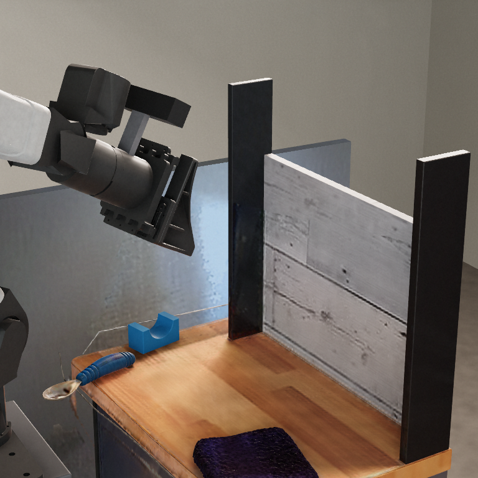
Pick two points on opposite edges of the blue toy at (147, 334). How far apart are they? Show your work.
Actual span ≈ 6.7 cm
Edges: (128, 341), (179, 323)
Apparent span = sqrt((179 - 128)^2 + (341 - 323)^2) = 54 px
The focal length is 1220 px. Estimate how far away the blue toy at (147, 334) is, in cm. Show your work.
Distance from the camera = focal length * actual span / apparent span = 1220 * 6.7 / 54 = 151.4 cm
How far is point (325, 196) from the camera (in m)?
1.386
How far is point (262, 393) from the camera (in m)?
1.417
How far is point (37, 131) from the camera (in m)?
1.125
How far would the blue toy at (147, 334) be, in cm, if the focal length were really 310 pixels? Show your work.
Distance from the camera = focal length * actual span / apparent span = 310 * 6.7 / 54 = 38.5 cm
